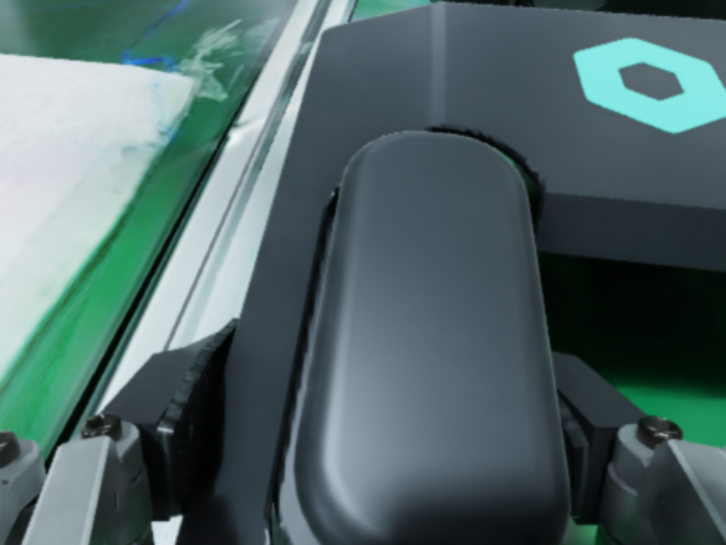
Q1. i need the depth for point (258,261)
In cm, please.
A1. 11.2 centimeters.

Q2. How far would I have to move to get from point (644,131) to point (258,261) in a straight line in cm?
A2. 10.4 centimeters.

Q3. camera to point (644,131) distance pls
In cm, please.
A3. 11.4 centimeters.

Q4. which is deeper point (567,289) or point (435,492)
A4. Point (567,289).

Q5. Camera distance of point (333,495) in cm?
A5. 6.0 centimeters.

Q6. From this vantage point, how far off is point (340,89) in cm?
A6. 14.3 centimeters.

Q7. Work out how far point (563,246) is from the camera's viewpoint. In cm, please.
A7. 10.5 centimeters.

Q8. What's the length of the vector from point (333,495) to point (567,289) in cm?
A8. 15.6 centimeters.

